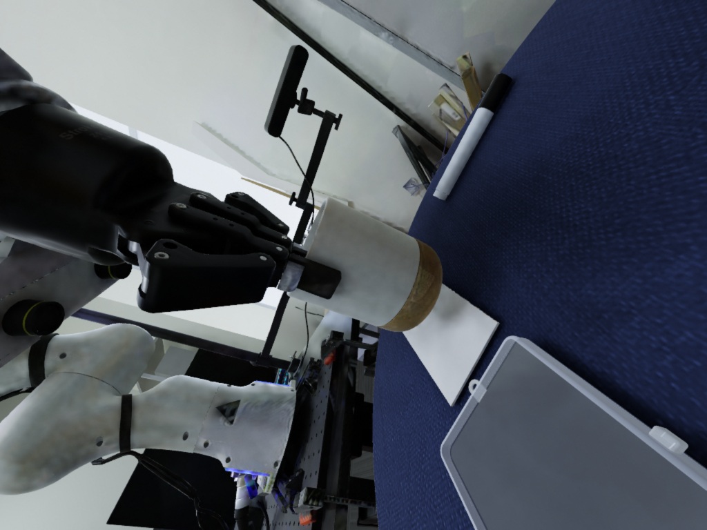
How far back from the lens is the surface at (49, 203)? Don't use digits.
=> one hundred twenty-one millimetres
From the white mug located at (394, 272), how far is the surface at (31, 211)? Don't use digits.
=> one hundred ninety-four millimetres
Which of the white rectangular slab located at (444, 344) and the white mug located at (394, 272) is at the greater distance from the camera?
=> the white rectangular slab
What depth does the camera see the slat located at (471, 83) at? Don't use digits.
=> seven hundred thirty-nine millimetres
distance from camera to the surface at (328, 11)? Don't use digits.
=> nine hundred forty-six millimetres
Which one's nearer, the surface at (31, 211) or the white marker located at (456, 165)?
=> the surface at (31, 211)
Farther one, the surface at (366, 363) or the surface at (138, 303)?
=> the surface at (366, 363)
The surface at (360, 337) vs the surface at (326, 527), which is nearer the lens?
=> the surface at (326, 527)
